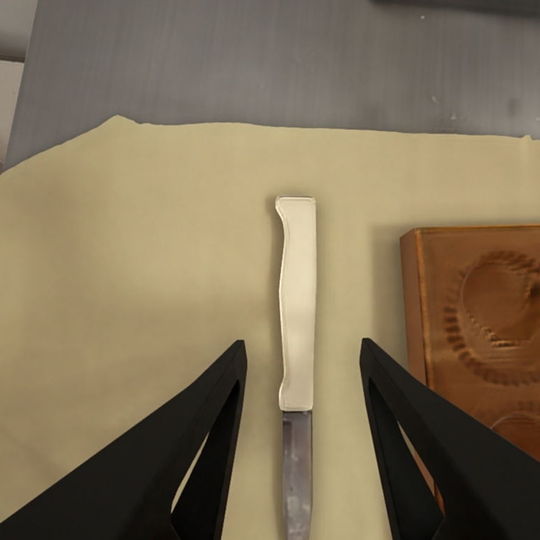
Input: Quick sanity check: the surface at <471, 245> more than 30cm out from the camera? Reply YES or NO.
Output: NO
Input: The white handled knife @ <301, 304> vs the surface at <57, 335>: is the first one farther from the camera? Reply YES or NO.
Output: NO
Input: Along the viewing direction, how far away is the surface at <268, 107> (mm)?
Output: 160mm
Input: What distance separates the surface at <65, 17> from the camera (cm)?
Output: 17.9cm
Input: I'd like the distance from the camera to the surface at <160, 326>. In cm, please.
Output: 14.8cm
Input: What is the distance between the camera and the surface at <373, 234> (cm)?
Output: 14.2cm
